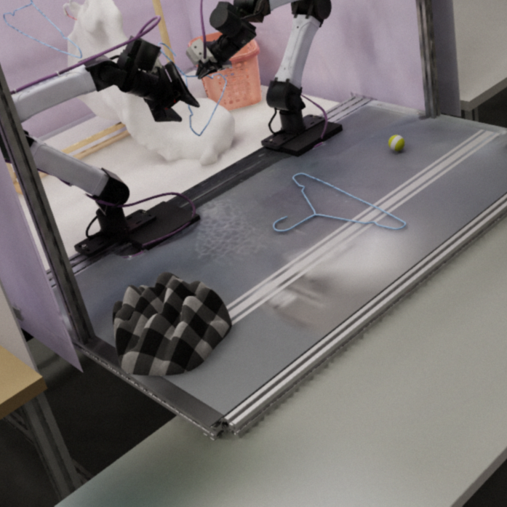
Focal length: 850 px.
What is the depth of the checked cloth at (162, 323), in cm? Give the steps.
True size ≈ 22.6 cm
Edge pixels: (112, 323), (232, 323)
Size in pixels = 232 - 112 = 120 px
Depth = focal length · true size / size in pixels = 850 · 22.6 / 120 = 160.1 cm
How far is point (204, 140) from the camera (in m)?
2.378
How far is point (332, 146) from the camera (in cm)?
229.8
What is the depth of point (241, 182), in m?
2.199
